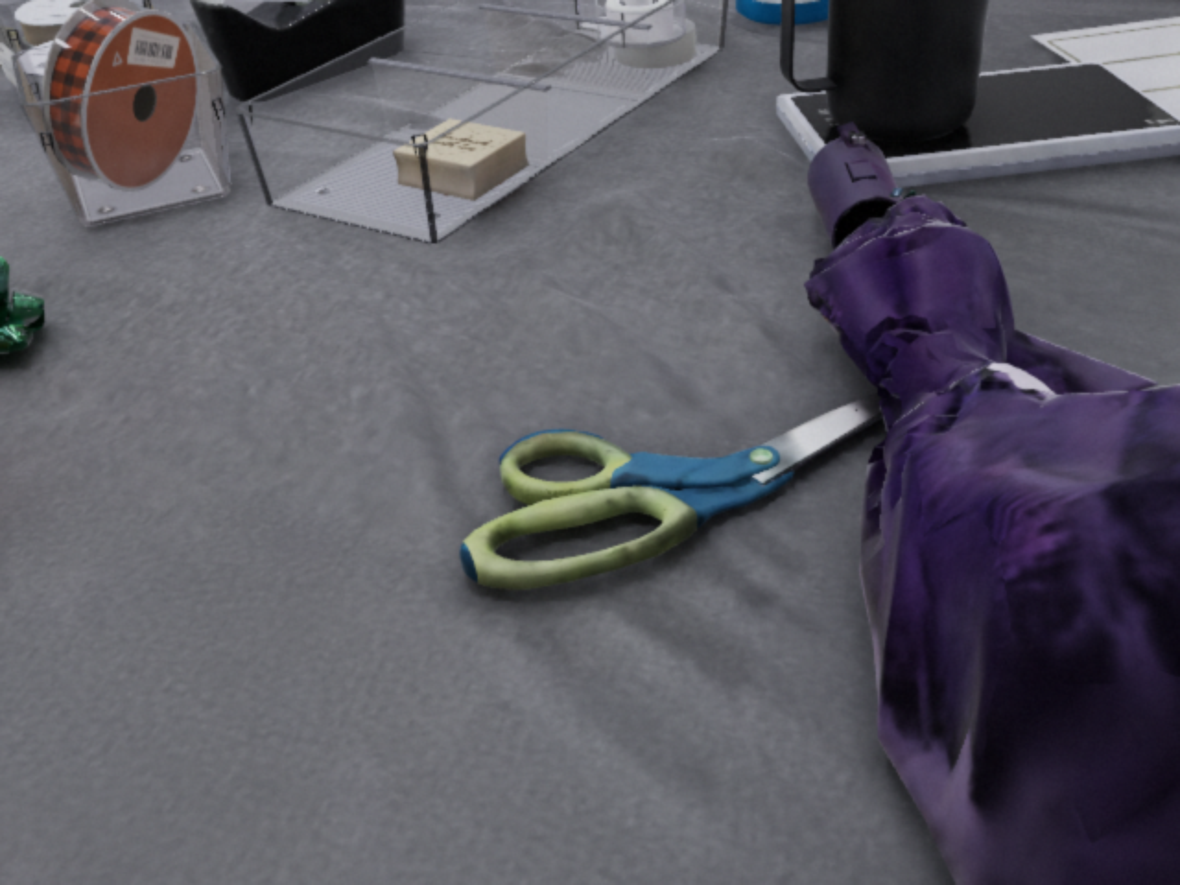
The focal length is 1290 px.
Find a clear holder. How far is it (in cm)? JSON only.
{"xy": [141, 161], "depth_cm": 68.1}
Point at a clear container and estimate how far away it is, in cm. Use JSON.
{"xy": [365, 109], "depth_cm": 75.5}
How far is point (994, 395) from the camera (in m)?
0.399
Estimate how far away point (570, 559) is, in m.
0.427
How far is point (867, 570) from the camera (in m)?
0.396
